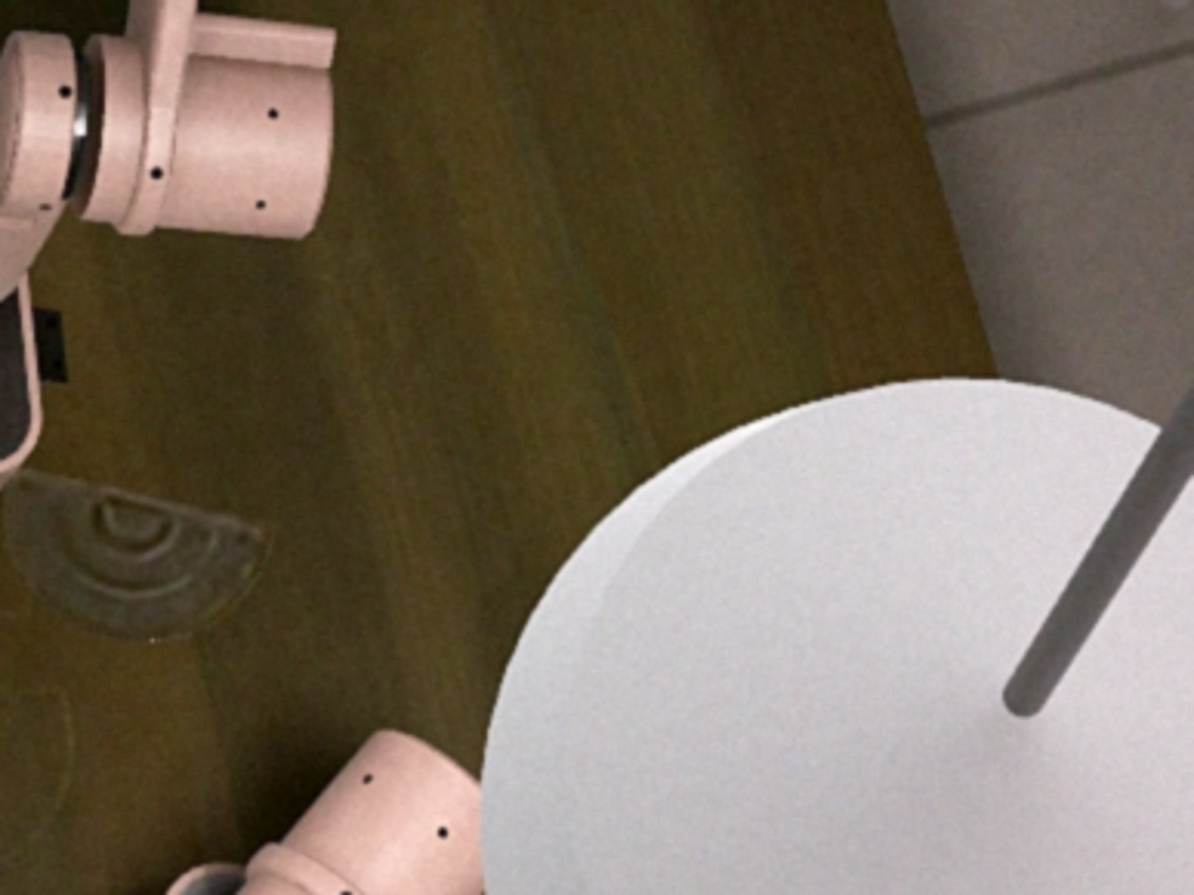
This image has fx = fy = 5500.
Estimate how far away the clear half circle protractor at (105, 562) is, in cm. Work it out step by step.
True size ~ 9.4 cm
Endpoints: (6, 540), (246, 593)
Size in pixels = sqrt((246 - 6)**2 + (593 - 540)**2) = 246 px
Depth = focal length * true size / size in pixels = 5500 * 9.4 / 246 = 210.2 cm
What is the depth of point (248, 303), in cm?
212.7
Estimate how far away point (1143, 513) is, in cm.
66.9
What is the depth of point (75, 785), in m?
2.075
